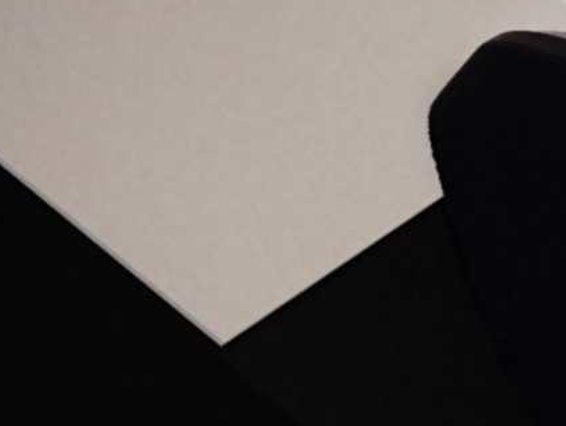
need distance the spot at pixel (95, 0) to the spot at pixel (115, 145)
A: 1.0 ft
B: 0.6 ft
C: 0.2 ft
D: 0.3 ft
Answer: D
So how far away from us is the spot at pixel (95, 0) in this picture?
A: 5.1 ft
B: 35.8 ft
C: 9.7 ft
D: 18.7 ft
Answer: A
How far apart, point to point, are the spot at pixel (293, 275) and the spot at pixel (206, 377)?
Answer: 0.3 ft
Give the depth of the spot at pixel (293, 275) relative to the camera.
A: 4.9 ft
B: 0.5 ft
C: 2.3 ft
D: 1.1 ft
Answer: A
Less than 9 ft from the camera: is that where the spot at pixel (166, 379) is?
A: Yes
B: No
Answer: A
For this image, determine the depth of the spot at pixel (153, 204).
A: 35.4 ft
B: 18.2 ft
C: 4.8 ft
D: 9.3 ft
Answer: C
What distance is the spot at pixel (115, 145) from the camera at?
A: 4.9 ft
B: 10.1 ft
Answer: A
